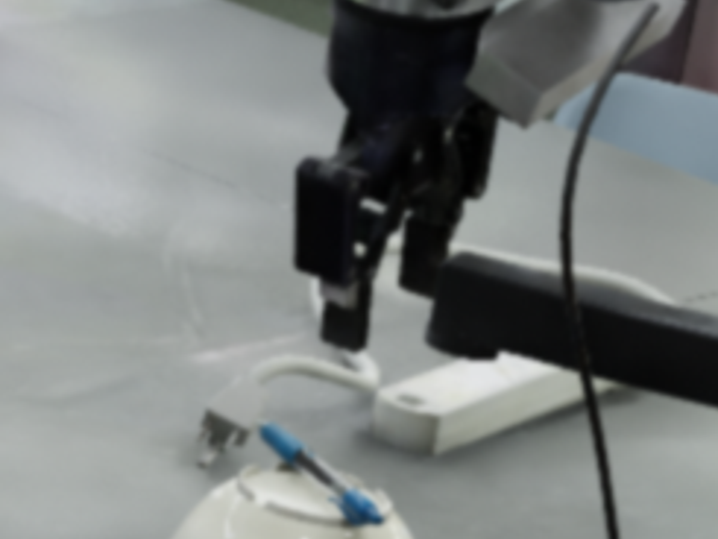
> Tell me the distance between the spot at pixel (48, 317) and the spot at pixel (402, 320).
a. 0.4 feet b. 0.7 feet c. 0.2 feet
b
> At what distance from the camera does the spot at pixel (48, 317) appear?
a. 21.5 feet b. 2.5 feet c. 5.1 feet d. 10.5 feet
d
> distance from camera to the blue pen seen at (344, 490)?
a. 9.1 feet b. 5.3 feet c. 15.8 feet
a
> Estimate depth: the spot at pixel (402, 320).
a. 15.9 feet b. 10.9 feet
b
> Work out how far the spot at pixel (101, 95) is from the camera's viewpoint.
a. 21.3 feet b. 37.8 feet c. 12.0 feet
c
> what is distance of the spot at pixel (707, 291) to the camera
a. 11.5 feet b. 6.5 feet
a
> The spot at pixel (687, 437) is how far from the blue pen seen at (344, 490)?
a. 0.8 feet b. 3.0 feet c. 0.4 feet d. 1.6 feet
d
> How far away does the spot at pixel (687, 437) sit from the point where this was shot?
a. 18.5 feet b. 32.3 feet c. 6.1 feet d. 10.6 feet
d
